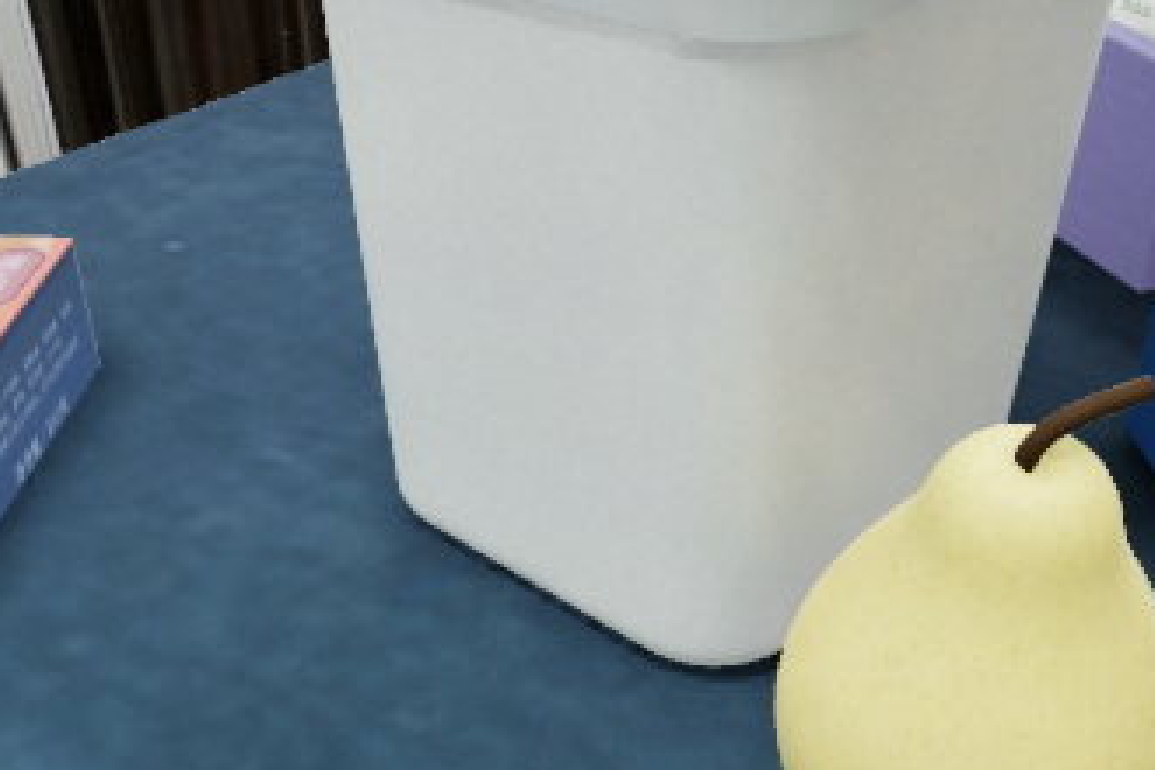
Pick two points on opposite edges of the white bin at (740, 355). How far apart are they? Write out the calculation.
True size ≈ 16.3 cm
Edge pixels: (350, 178), (1049, 247)
Apparent size = √((1049 − 350)² + (247 − 178)²) = 702 px
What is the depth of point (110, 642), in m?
0.397
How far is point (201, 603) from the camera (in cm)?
40.6
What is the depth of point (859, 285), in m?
0.309
